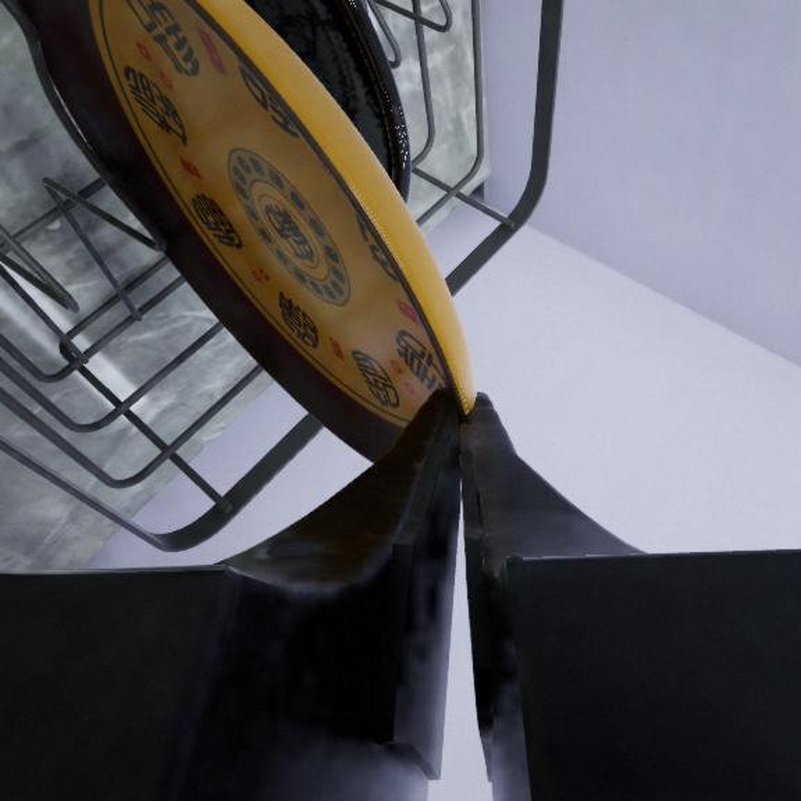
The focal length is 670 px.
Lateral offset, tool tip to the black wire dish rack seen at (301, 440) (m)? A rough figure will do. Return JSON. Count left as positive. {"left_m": 0.08}
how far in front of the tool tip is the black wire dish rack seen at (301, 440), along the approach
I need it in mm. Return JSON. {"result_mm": 62}
